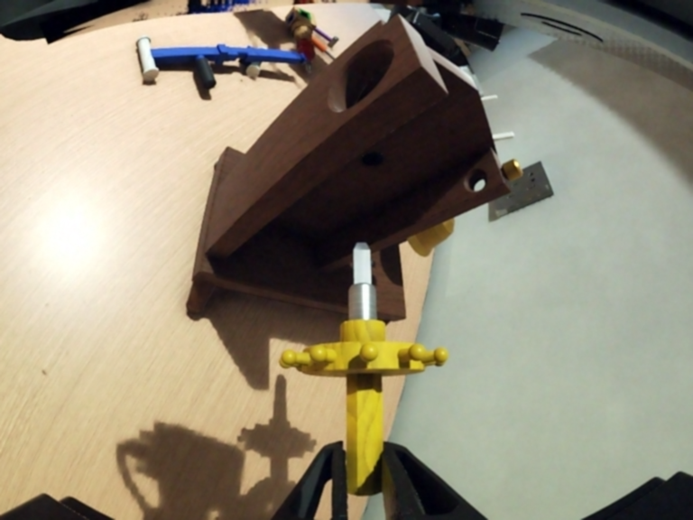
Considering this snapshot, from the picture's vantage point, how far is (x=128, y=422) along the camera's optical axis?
4.85 inches

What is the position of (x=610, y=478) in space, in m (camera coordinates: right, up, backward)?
(0.164, -0.136, -0.101)

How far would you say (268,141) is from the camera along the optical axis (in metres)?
0.12

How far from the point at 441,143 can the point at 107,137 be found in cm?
21.9

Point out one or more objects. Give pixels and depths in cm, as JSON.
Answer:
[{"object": "dark brown wooden stand", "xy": [420, 147], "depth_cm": 13.1}, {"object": "yellow knobbed rod", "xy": [364, 408], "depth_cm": 8.9}]

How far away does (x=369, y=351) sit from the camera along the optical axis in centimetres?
7.4

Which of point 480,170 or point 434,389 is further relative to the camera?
point 434,389

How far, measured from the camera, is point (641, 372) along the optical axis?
0.429 feet

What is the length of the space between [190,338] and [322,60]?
43.0 cm

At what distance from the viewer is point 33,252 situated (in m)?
0.11

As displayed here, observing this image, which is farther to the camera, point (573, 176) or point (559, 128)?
point (559, 128)

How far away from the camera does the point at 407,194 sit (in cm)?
16.1

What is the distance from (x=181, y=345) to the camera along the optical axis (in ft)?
0.54

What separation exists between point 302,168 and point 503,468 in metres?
0.23

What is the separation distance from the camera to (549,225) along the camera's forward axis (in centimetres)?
29.6

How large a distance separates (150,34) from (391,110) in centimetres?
30.1

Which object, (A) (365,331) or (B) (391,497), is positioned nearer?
(B) (391,497)

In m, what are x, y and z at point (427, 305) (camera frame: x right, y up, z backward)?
(0.099, -0.056, -0.363)
